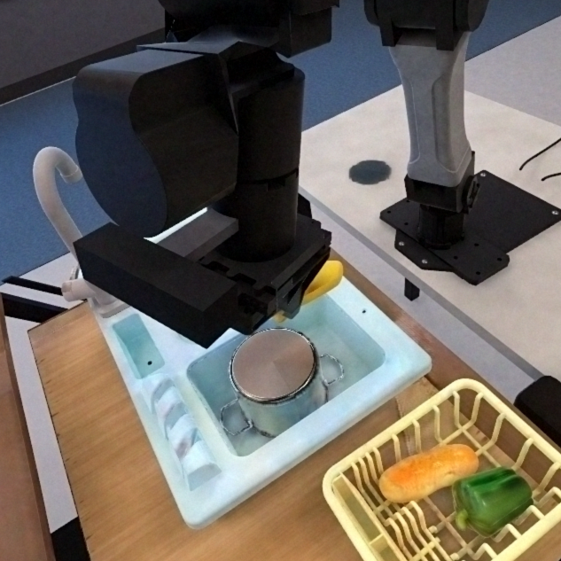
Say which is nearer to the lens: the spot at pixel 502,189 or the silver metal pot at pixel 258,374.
silver metal pot at pixel 258,374
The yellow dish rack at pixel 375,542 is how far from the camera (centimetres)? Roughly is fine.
37
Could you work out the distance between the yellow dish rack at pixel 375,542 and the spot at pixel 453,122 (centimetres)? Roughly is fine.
41
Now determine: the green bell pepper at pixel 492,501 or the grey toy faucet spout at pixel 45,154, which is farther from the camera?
grey toy faucet spout
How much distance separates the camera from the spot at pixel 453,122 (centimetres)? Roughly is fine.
50
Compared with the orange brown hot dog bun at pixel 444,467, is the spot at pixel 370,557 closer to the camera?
yes
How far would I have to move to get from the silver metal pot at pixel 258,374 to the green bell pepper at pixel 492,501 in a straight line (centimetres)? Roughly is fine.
22
